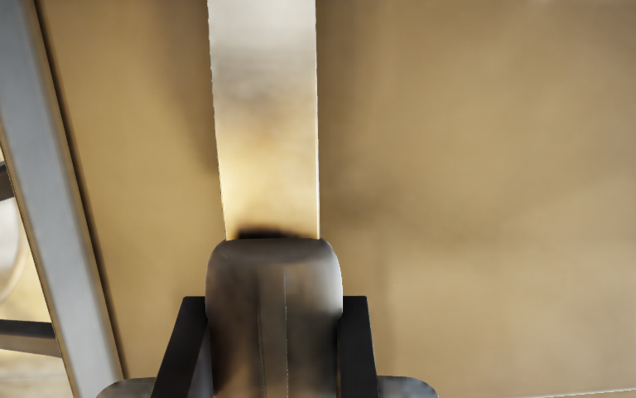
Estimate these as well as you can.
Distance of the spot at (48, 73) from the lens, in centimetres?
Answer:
Roughly 16.4 cm from the viewpoint.
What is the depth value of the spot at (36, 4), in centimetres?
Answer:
15.6 cm, roughly.
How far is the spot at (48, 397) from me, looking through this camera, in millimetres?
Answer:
Approximately 320 mm.
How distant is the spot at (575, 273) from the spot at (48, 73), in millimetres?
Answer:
Somewhere around 157 mm.
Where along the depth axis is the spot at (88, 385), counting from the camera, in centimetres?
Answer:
It's 20.1 cm away.
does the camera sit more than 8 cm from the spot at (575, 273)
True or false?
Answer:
True
